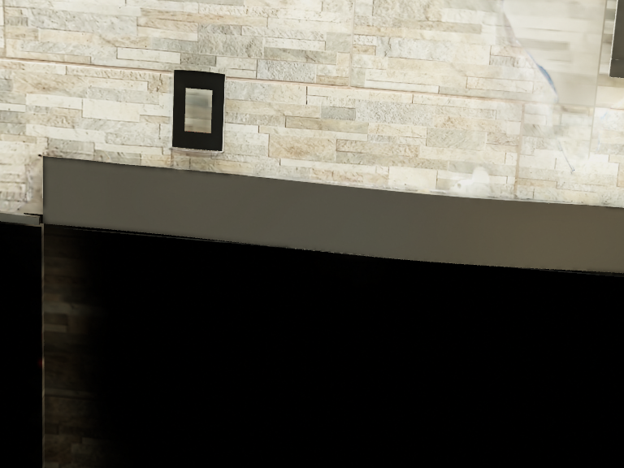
**Question:** What's the camera depth reading for the wall socket plate at column 188, row 80? Reply in plain English.
**Answer:** 9.9 feet.

**Question:** Any idea how far the wall socket plate at column 188, row 80 is from pixel column 285, row 152? Reply in plain English.
**Answer:** The distance is about 0.6 feet.

**Question:** Estimate how far from the lens pixel column 448, row 446 is. Reply in plain English.
**Answer:** Looks like 10.5 feet.

**Question:** If I drew a straight line from pixel column 193, row 67 to pixel column 448, row 446, how long would it be? Reply in plain English.
**Answer:** That's roughly 2.6 feet.

